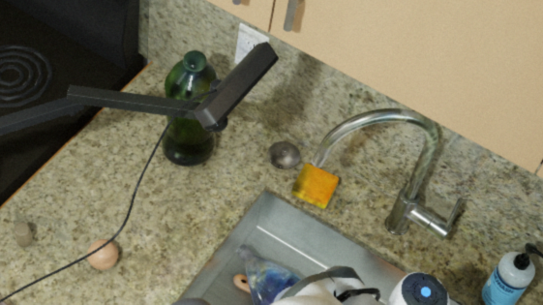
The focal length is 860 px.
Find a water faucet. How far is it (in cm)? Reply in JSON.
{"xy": [424, 218], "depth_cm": 163.9}
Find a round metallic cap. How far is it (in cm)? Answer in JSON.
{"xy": [279, 157], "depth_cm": 178.7}
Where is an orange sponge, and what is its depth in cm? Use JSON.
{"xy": [319, 181], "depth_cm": 173.9}
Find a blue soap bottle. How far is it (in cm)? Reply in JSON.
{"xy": [508, 291], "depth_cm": 155.4}
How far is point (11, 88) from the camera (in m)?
1.84
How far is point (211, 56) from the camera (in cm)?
181.2
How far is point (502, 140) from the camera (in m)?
1.08
